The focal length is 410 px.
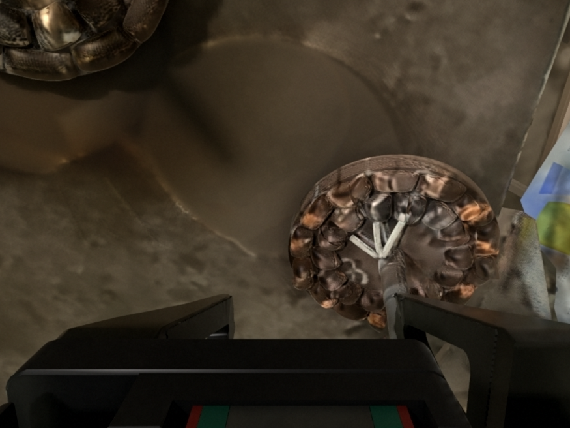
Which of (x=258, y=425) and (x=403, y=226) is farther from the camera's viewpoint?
(x=403, y=226)

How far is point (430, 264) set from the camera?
287 millimetres

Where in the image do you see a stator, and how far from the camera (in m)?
(369,216), 0.259 m

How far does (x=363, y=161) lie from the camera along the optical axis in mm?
256

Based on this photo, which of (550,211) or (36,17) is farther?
(550,211)

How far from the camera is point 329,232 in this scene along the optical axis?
27.1cm

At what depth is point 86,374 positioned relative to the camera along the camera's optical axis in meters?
0.064

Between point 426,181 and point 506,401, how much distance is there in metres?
0.180

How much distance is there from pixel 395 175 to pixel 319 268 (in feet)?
0.310

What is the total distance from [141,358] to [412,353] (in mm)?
43

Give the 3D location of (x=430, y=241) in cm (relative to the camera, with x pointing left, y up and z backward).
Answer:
(-9.7, -1.8, -27.4)

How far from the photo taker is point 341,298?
31.4cm

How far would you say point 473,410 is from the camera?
0.291 ft

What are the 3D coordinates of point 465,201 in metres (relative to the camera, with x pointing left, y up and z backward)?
(-0.109, 0.008, -0.248)

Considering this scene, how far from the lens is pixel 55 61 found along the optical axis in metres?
0.215

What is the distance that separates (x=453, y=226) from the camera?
261 mm

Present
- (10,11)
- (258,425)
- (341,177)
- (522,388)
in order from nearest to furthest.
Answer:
(258,425)
(522,388)
(10,11)
(341,177)
